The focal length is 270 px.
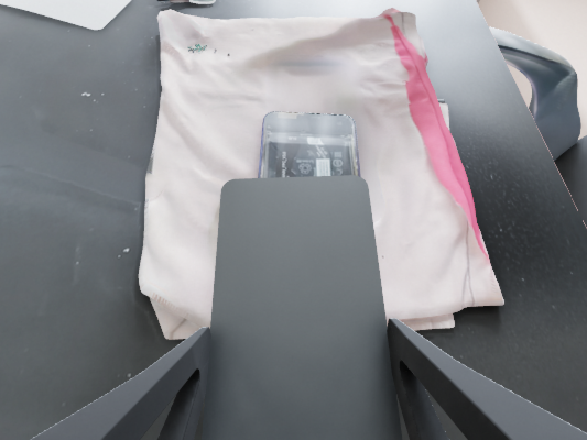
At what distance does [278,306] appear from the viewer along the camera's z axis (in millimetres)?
112

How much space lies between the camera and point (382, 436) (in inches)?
3.71

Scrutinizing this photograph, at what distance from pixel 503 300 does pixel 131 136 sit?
293mm

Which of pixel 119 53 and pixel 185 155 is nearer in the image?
pixel 185 155

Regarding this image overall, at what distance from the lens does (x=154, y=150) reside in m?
0.21

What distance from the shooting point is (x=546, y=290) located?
0.593ft

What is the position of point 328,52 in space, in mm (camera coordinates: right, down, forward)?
(35, -165, 267)

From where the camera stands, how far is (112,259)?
178 mm

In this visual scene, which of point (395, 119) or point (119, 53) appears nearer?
point (395, 119)

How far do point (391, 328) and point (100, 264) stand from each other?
7.00 inches

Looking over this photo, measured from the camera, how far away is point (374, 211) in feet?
0.64

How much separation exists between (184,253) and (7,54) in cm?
27.6

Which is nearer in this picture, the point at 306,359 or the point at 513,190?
the point at 306,359

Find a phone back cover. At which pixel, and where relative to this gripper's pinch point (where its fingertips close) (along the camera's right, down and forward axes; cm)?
(312, 355), offset (0.5, 0.6, -0.4)

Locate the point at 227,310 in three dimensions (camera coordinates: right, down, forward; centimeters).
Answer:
(-2.7, 3.7, 11.2)

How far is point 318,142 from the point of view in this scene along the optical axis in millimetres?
210

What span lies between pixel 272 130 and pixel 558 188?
0.764ft

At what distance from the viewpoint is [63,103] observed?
9.13 inches
